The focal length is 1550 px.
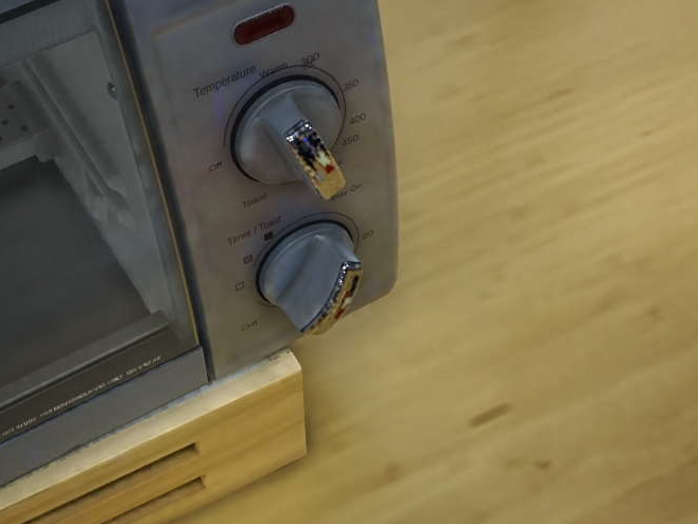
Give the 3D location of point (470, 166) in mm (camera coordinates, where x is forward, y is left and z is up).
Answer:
(697, -55, 43)

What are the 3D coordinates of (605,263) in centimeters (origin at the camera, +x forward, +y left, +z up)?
(66.5, -11.0, -0.1)

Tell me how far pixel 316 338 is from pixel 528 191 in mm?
122

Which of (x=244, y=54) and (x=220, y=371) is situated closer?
(x=244, y=54)

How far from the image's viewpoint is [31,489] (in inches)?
20.84

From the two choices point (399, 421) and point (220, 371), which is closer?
point (220, 371)

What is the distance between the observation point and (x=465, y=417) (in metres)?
0.62

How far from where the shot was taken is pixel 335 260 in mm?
509

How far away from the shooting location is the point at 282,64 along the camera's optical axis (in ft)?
1.53

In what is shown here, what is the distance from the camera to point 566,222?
0.68 meters

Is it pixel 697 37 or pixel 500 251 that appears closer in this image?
pixel 500 251

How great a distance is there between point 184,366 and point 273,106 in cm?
11.0

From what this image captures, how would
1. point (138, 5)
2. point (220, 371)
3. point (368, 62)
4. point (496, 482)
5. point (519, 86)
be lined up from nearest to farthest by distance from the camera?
point (138, 5) → point (368, 62) → point (220, 371) → point (496, 482) → point (519, 86)

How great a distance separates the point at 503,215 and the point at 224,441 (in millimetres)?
182

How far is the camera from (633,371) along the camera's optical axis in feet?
2.08

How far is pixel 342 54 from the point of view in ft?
1.56

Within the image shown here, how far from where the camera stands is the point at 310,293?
1.695 feet

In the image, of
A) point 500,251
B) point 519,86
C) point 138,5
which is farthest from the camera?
point 519,86

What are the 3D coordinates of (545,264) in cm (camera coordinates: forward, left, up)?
(66.5, -8.5, -0.1)

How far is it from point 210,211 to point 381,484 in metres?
0.17

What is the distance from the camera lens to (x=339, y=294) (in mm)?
509

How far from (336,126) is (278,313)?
8.4 centimetres

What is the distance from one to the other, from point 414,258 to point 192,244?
19.4 centimetres
